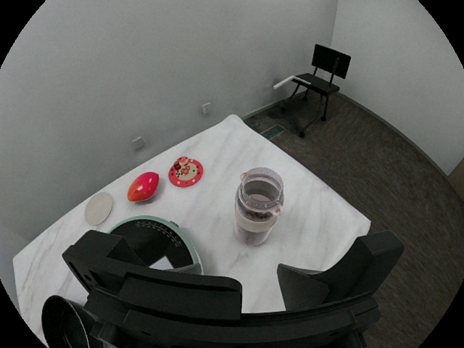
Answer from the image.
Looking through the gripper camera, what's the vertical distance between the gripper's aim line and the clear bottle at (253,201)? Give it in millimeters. up 10
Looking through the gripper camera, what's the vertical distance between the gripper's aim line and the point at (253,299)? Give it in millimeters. down 228
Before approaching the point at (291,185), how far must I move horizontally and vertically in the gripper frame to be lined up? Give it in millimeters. right 155 and down 70
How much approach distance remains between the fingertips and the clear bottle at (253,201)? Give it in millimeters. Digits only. 110
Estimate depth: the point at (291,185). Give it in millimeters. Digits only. 492
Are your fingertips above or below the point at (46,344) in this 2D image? above
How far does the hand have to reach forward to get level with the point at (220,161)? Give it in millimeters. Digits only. 427
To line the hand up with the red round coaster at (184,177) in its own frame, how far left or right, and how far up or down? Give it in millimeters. left 162 and down 55
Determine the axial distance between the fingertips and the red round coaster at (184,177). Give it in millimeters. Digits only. 366
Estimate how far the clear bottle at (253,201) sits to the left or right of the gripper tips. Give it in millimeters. right 19
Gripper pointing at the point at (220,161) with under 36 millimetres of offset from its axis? no
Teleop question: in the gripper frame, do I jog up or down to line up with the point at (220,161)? down
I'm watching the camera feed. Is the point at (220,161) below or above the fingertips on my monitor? above
